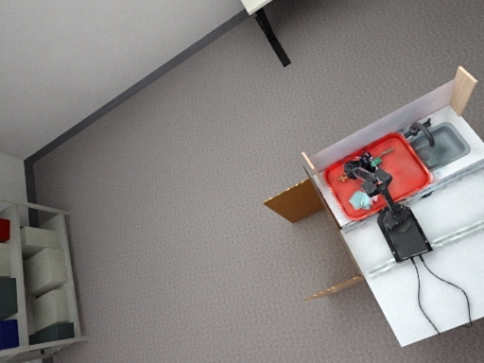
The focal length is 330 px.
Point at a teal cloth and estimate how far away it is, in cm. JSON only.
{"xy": [357, 203], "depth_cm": 152.3}
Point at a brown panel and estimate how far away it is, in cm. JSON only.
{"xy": [299, 209], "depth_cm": 214.4}
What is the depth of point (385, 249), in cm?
146.3
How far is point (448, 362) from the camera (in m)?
1.832
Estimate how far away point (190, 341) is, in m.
2.446
